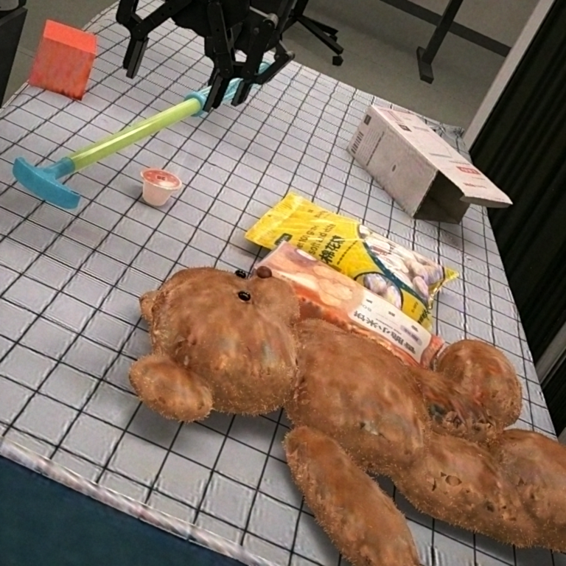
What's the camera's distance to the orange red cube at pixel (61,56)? about 120.0 cm
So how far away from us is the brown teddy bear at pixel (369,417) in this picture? about 77.1 cm
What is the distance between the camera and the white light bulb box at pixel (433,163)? about 133.6 cm
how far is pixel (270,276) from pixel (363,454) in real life about 17.3 cm
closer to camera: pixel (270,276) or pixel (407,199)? pixel (270,276)
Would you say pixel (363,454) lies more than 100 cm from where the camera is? no
